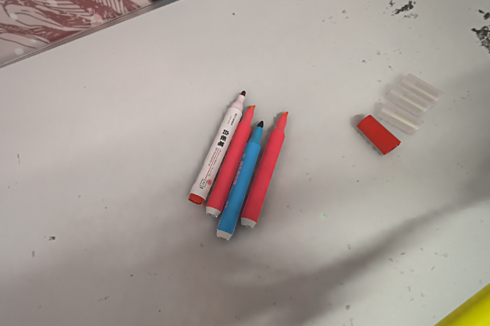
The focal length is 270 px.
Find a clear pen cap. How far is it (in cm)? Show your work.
Pixel: (410, 102)
Edges: (391, 90), (426, 111)
Span in the image = sqrt((426 - 391)**2 + (111 - 90)**2) = 41 px
Real span ~ 3.7 cm
Distance = focal length * real span / span in the image = 270 * 3.7 / 41 = 24.4 cm
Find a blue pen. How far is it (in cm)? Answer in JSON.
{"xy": [232, 216], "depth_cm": 24.2}
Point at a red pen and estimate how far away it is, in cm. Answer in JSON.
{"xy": [249, 209], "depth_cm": 24.1}
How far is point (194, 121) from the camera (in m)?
0.294
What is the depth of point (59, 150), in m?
0.307
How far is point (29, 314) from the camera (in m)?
0.256
